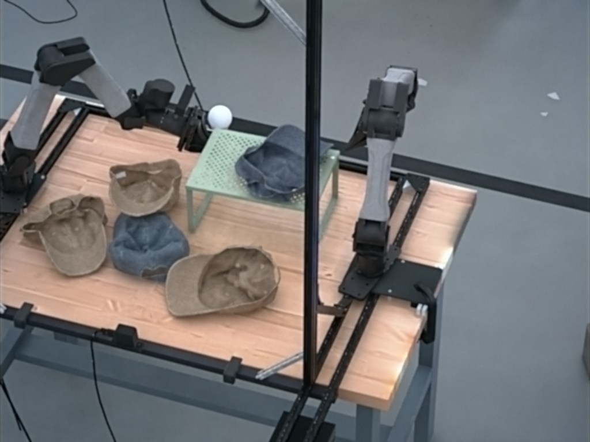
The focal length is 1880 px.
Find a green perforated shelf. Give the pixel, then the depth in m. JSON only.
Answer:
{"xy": [201, 163], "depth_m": 4.549}

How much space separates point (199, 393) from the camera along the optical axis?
16.197ft

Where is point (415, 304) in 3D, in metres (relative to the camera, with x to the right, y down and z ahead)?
(0.280, 0.195, 4.382)

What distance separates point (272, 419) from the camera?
4.870 metres

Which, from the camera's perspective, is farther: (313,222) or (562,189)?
(562,189)

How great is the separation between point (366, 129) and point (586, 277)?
5.309ft

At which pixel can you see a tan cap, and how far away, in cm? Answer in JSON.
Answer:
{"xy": [204, 286], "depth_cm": 444.4}

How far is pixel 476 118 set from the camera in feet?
20.562

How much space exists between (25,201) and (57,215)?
4.66 inches

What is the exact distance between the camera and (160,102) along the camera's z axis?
4.609 meters

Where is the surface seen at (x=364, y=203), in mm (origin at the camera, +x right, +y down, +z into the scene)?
(161, -41, 4349)

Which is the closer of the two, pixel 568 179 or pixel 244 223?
pixel 244 223

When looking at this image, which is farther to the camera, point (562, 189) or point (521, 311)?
point (562, 189)

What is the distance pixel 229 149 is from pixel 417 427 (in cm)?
104.7

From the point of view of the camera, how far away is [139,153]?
15.788 feet

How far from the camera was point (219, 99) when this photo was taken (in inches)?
249.72

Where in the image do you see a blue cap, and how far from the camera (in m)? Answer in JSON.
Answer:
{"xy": [269, 169], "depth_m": 4.471}

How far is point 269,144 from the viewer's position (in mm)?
4551

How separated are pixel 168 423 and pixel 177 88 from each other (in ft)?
4.980

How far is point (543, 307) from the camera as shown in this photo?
560.0cm
